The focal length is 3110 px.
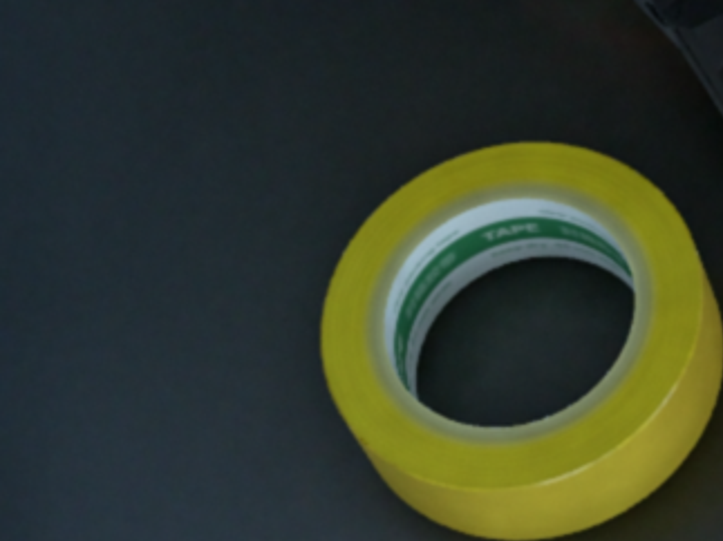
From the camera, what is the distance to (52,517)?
983mm

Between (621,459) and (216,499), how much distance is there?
5.46 inches

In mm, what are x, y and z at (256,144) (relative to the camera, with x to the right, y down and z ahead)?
(-35, -42, 1029)

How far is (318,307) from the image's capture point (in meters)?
0.992

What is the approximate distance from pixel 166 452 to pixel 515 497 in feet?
0.432

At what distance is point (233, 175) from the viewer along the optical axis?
3.364ft

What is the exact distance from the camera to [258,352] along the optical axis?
0.991m

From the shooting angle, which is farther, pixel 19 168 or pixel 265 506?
pixel 19 168

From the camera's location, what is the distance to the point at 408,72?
102.6cm

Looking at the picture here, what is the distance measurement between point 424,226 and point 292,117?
0.097 meters

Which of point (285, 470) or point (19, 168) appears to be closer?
point (285, 470)

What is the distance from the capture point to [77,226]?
103.3 cm

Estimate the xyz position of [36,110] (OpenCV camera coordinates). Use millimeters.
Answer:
(-110, -54, 1060)

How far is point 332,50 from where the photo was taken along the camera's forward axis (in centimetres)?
103.9

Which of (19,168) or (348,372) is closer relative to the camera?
(348,372)

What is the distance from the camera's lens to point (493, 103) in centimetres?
101.1

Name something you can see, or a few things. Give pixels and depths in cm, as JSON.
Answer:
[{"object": "yellow tape roll", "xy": [448, 200], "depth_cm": 95.3}]

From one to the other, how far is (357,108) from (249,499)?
0.142m
